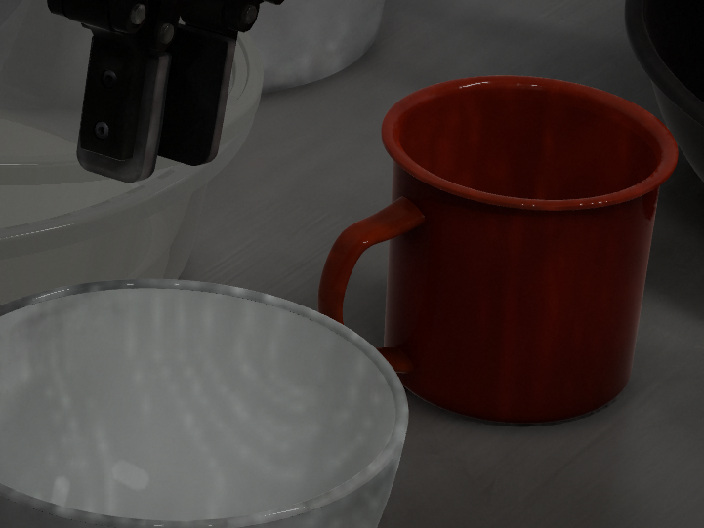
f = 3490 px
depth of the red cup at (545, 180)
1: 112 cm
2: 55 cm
1
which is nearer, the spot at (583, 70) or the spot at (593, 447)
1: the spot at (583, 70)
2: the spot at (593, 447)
2
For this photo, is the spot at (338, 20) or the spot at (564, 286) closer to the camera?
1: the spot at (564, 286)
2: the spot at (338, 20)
1
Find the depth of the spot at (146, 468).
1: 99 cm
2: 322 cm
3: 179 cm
1
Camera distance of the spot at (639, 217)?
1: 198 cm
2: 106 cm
2
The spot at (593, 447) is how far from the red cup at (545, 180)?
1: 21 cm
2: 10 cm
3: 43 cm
2
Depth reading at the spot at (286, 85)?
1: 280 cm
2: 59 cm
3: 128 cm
3
